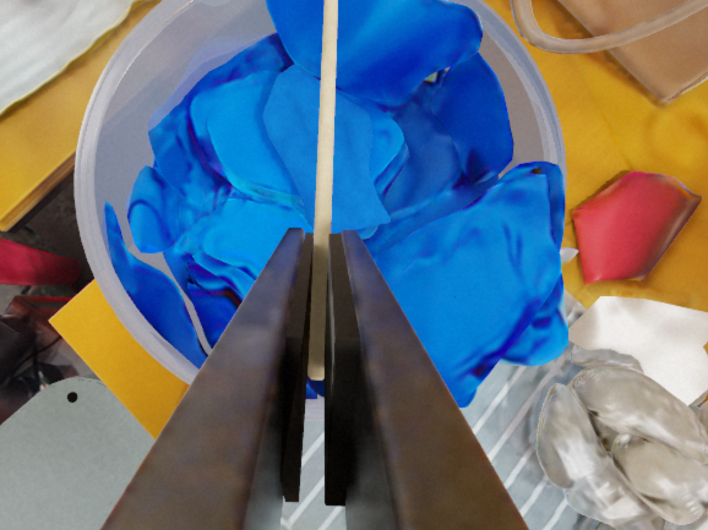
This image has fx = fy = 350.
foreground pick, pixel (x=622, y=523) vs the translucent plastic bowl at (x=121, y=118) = the translucent plastic bowl at (x=121, y=118)
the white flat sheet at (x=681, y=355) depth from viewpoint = 255 millimetres
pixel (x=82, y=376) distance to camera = 394 millimetres
